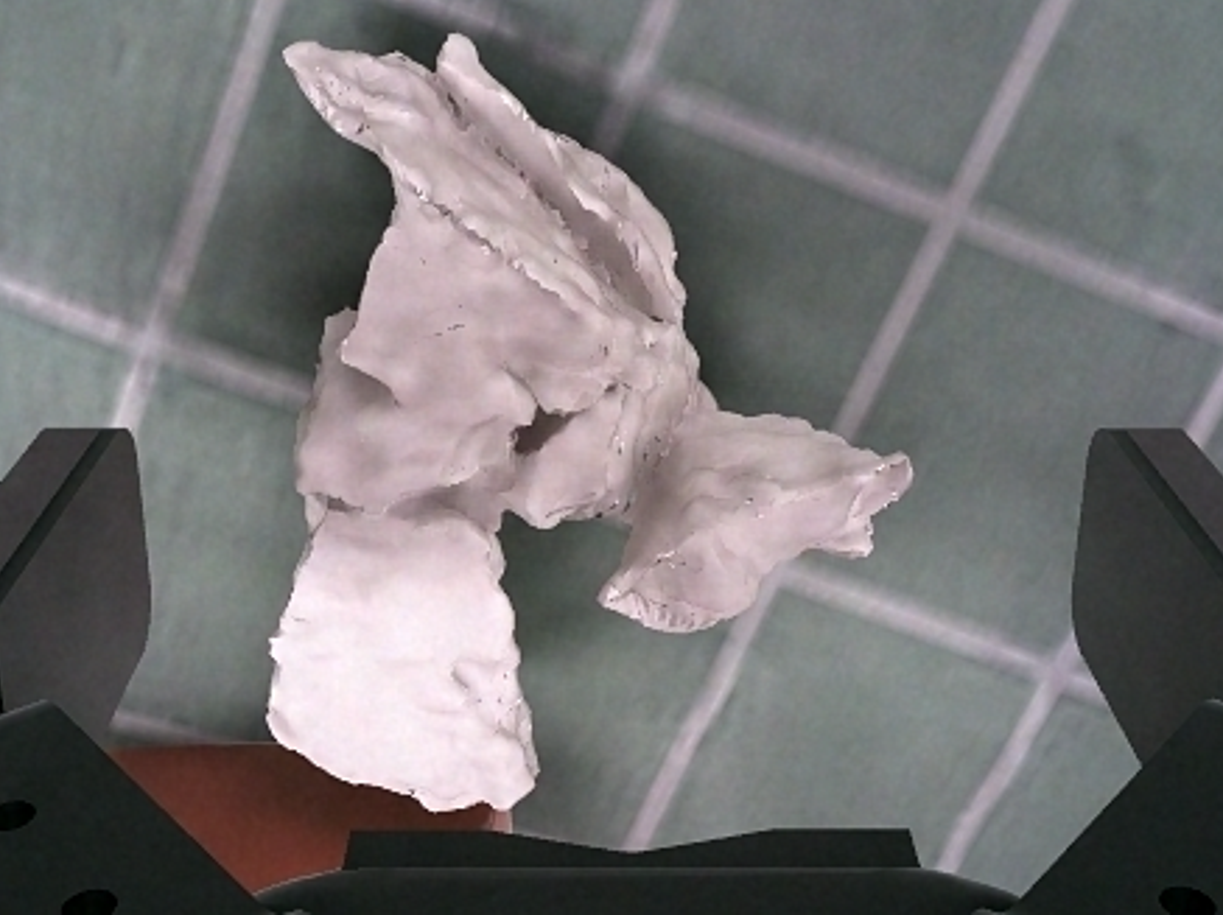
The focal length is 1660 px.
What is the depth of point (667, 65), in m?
0.18
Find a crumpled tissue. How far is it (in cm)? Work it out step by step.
Location: (390, 675)
Opposite edges: (299, 418), (827, 432)
Size in pixels = √((827 - 299)² + (432 - 418)²) = 528 px
True size ≈ 5.6 cm
Distance from the camera = focal length × true size / size in pixels = 1660 × 5.6 / 528 = 17.6 cm
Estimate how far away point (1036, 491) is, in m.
0.20
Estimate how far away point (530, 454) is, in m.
0.16
